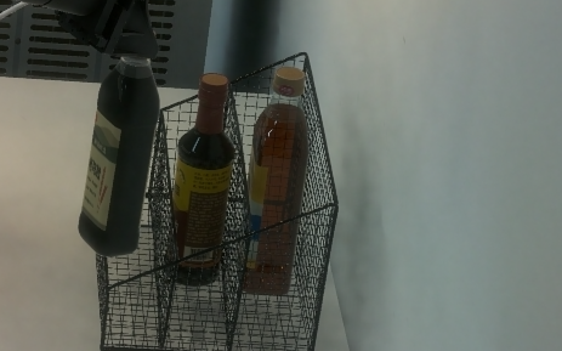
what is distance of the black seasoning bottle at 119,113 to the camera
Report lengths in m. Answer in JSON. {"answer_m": 2.97}
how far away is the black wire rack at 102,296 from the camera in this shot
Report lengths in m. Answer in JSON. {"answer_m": 3.18}
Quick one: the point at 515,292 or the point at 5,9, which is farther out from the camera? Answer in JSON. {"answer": "point at 5,9"}
